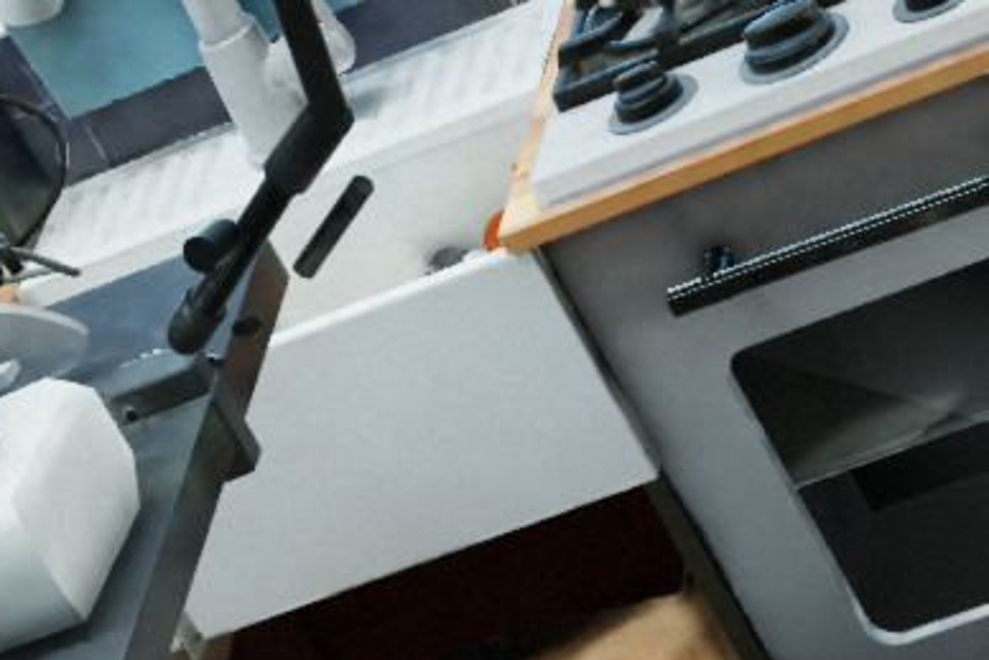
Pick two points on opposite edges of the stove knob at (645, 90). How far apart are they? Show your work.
True size: about 3.4 cm
Edge pixels: (614, 106), (675, 76)
Size in the image = sqrt((675 - 614)^2 + (106 - 76)^2) = 68 px
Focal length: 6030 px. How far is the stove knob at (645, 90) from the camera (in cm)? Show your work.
Distance from the camera = focal length * true size / size in the image = 6030 * 3.4 / 68 = 301.5 cm
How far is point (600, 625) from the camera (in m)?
3.212
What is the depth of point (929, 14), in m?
2.979
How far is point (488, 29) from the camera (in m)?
3.303
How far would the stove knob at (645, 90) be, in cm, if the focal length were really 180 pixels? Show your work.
Distance from the camera = focal length * true size / size in the image = 180 * 3.4 / 68 = 9.0 cm
